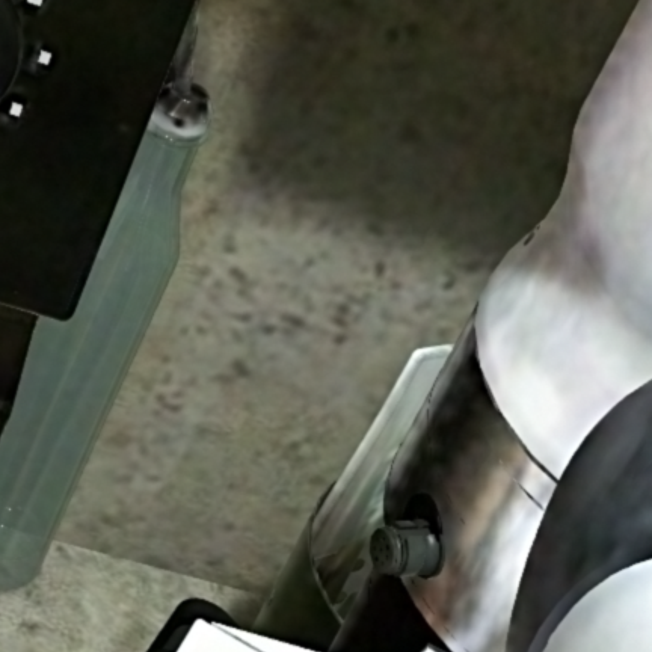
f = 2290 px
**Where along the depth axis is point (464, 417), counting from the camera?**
40.2 centimeters

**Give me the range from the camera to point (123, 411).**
89.0 centimeters

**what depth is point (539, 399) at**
38.4 centimeters

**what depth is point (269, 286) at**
86.0 centimeters

